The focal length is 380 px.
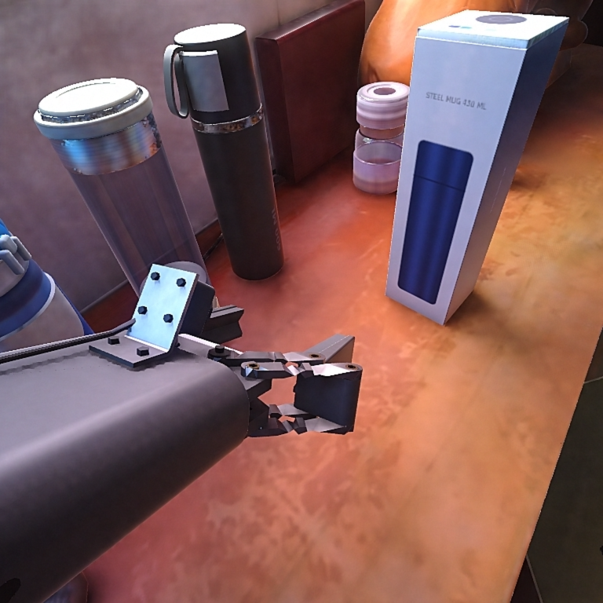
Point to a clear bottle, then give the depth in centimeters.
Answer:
[135, 228], 28.0 centimeters

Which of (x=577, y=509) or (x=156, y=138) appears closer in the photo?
(x=156, y=138)

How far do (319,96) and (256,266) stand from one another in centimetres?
29.2

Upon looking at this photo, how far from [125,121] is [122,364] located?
0.539 feet

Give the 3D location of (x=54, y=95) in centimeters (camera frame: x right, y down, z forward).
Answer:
(-16.0, -13.3, 24.6)

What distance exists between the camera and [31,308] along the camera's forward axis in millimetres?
240

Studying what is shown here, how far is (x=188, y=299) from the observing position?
161 mm

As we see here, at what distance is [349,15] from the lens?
528mm

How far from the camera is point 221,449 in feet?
0.474

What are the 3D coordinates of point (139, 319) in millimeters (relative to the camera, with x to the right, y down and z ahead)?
(-72, 8, 168)

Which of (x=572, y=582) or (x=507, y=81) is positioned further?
(x=572, y=582)

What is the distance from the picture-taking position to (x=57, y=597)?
230 millimetres

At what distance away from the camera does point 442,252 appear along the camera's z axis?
1.073ft

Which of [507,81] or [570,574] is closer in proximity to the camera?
[507,81]

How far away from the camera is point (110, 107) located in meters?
0.229

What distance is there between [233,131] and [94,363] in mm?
242

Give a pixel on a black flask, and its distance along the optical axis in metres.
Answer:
(239, 188), 0.357 metres

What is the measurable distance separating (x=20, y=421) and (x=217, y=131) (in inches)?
10.89

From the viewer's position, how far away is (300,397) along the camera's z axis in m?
0.192
